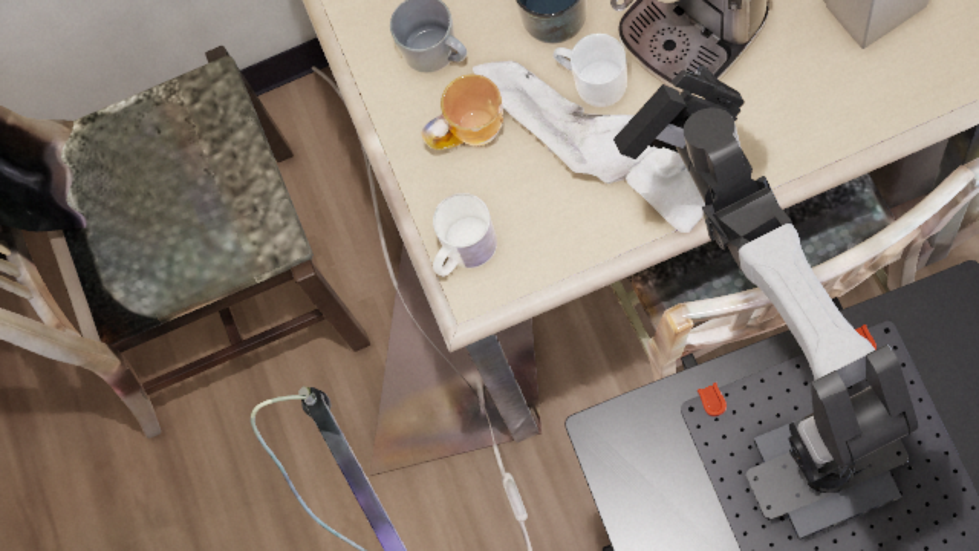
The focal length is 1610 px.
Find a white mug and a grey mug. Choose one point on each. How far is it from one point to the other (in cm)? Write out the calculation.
White mug: at (591, 78), depth ≈ 231.0 cm
Grey mug: at (426, 42), depth ≈ 236.1 cm
Gap in the image plane ≈ 24.7 cm
Depth gap = 236.1 − 231.0 = 5.1 cm
Straight-line distance = √(gap in the image plane² + depth gap²) = √(24.7² + 5.1²) = 25.2 cm
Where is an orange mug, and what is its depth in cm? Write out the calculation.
Location: (468, 101)
Edges: (450, 148), (489, 78)
Span in pixels = √((489 − 450)² + (148 − 78)²) = 80 px
Actual span ≈ 11.8 cm
Distance from the camera = focal length × actual span / span in pixels = 1610 × 11.8 / 80 = 237.5 cm
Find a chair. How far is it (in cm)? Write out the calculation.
Location: (191, 254)
Edges: (91, 113), (199, 373)
Span in pixels = √((199 − 91)² + (373 − 113)²) = 282 px
Actual span ≈ 49.3 cm
Distance from the camera = focal length × actual span / span in pixels = 1610 × 49.3 / 282 = 281.5 cm
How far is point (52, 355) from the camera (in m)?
2.506
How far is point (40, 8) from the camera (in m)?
2.719
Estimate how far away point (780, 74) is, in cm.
228.2
